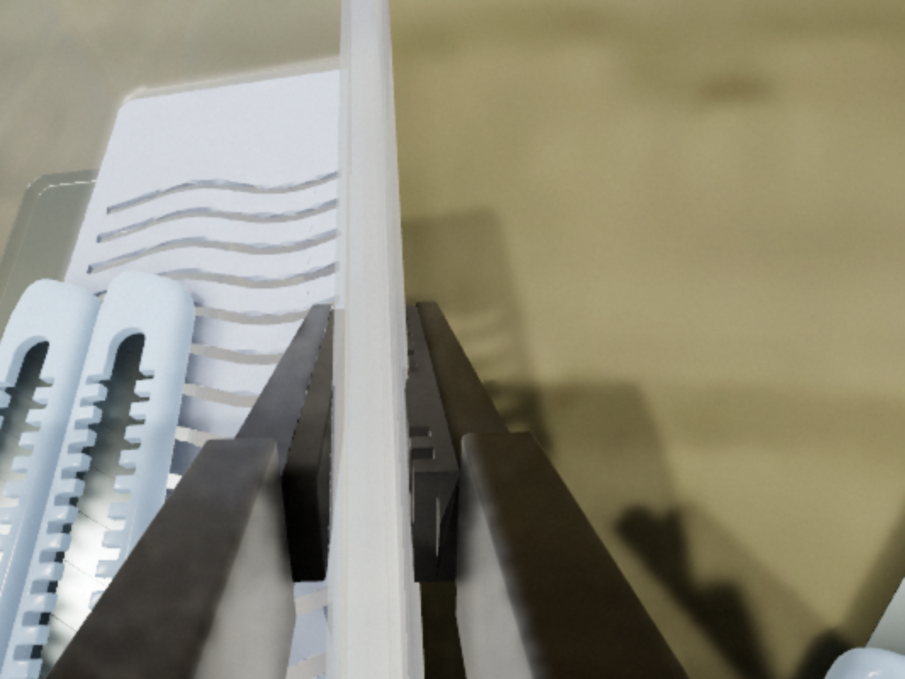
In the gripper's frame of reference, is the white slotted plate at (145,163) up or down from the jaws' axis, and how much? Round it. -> 3 cm up
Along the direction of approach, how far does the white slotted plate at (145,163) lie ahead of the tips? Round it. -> Approx. 9 cm
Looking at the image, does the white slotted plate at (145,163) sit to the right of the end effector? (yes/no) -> No
